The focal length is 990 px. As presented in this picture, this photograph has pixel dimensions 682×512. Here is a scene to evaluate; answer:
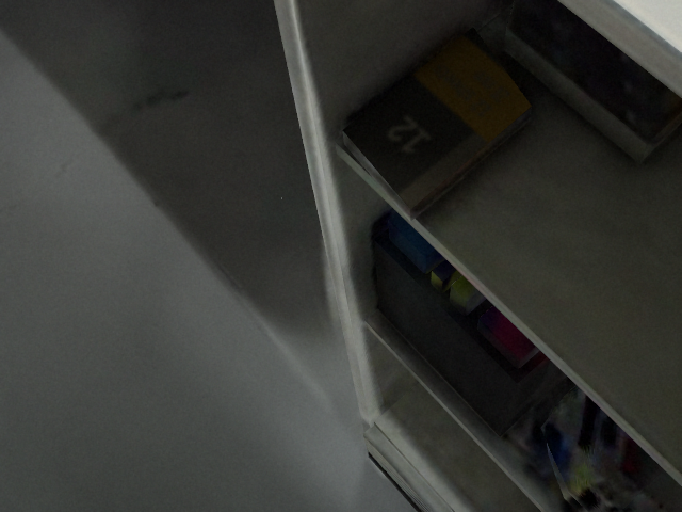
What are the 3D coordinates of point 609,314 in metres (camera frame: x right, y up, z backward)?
(0.130, -0.028, -0.482)

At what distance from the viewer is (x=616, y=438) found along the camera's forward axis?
2.247 feet

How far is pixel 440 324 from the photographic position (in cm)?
67.2

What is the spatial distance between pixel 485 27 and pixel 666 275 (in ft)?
0.571

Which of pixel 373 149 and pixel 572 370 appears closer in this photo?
pixel 572 370

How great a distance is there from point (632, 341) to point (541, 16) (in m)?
0.182

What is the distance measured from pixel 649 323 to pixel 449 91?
0.517 feet

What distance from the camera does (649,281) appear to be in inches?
19.21

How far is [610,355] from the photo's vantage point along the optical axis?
473 mm

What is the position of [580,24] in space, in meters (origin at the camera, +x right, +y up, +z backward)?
(0.128, 0.124, -0.529)

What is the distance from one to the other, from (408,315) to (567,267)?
0.240 m

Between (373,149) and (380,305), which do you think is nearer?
(373,149)

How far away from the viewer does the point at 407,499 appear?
1122 millimetres

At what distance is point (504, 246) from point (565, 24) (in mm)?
128

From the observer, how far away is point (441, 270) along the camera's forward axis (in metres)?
0.633

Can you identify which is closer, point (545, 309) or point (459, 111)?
point (545, 309)

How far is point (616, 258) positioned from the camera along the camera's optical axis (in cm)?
49.4

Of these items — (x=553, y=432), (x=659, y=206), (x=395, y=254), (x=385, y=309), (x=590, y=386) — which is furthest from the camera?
(x=385, y=309)

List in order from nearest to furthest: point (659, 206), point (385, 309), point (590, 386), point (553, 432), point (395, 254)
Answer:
point (590, 386) → point (659, 206) → point (395, 254) → point (553, 432) → point (385, 309)

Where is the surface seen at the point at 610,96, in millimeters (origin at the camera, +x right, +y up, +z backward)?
(138, 82, -509)

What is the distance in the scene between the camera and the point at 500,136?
0.515 m

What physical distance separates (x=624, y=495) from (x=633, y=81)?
29.7 centimetres

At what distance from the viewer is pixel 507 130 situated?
0.517 metres
